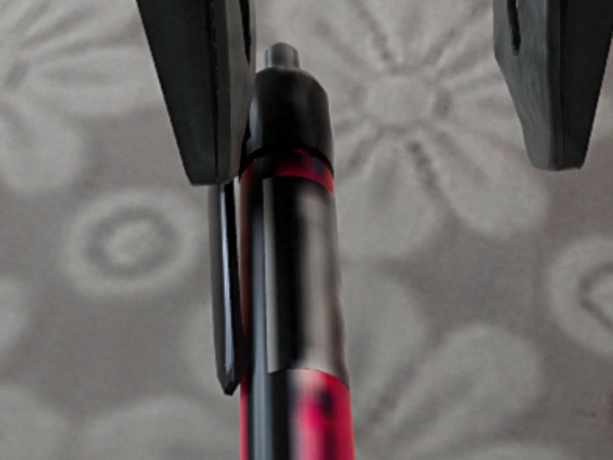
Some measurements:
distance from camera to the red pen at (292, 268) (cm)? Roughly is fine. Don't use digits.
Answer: twelve centimetres
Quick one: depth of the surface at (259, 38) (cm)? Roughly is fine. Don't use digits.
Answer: thirty centimetres
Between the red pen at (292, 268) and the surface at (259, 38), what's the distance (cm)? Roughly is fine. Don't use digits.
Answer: eighteen centimetres
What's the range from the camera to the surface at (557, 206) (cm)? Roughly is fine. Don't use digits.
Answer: twenty-six centimetres
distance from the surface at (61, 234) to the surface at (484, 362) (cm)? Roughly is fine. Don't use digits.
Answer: nine centimetres
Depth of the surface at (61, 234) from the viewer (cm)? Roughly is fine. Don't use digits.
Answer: twenty-six centimetres
